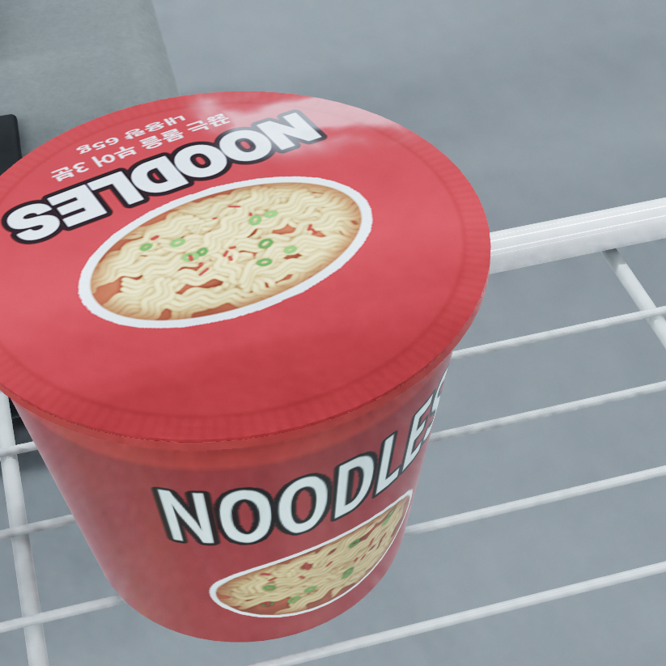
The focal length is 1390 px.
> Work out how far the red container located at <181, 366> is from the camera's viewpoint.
21.8 centimeters
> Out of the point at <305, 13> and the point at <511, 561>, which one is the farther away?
the point at <305, 13>
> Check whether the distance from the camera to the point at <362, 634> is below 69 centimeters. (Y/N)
N
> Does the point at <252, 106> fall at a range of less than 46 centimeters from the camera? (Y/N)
Y
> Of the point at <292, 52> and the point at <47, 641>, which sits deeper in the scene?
the point at <292, 52>
